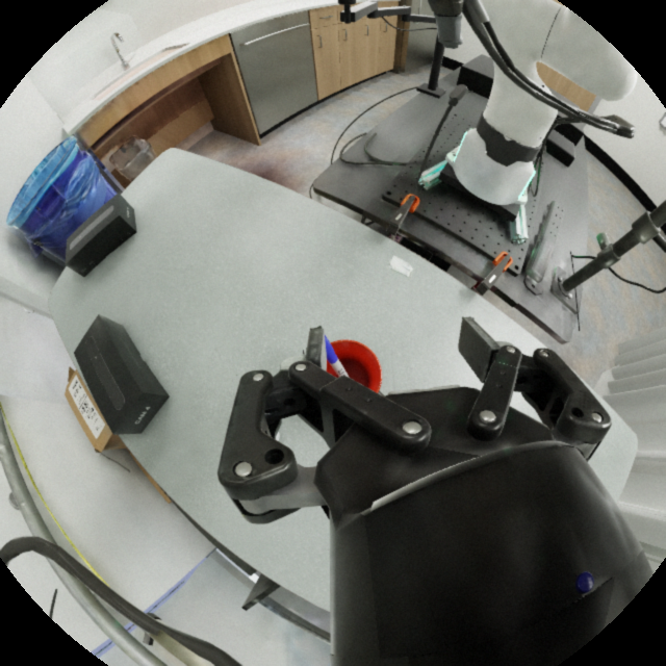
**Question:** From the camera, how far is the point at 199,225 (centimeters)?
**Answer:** Roughly 50.8 cm.

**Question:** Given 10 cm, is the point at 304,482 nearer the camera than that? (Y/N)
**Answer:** Y.

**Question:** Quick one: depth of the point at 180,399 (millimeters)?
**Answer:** Its depth is about 414 mm.

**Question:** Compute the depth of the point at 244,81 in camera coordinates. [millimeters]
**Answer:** 1090 mm or so.

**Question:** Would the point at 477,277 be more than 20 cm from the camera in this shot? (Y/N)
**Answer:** Y.

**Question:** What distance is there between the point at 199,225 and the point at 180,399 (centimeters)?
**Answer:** The distance is about 35.4 cm.

